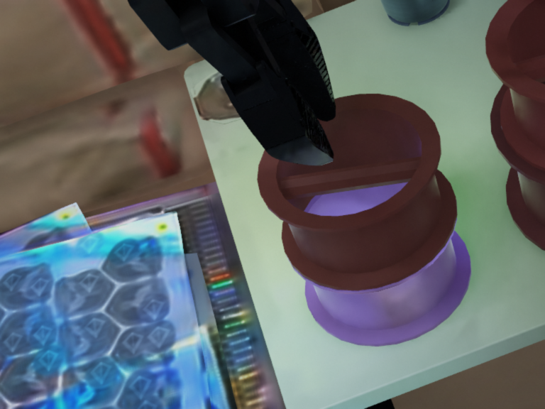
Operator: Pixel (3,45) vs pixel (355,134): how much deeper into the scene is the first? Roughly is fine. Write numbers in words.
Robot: twenty-one centimetres
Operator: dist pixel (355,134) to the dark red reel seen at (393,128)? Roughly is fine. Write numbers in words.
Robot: three centimetres
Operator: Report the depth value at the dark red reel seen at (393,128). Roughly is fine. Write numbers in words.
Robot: eighty centimetres
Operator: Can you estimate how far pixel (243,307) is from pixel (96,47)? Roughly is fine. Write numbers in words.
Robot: twenty-eight centimetres
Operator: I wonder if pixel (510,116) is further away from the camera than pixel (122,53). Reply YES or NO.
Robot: NO
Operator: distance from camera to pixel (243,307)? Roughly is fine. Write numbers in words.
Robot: ninety centimetres
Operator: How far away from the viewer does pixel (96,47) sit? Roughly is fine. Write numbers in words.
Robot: one hundred four centimetres
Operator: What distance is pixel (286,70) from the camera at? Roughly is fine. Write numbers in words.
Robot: seventy-four centimetres
